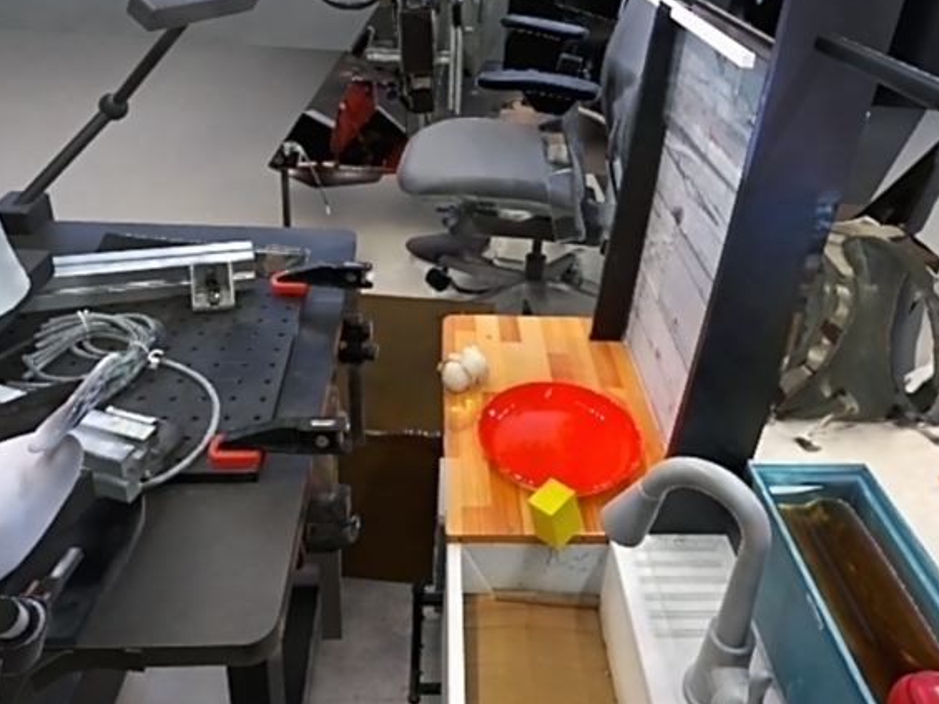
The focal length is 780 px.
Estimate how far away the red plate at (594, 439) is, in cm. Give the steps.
Real size ≈ 18.3 cm
Opposite edges: (477, 427), (641, 447)
Size in the image = √((641 − 477)² + (447 − 427)²) = 165 px
Depth = focal length × real size ÷ size in the image = 780 × 18.3 ÷ 165 = 86.5 cm
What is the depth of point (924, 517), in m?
1.63
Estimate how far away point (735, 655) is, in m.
0.57
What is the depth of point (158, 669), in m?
1.20
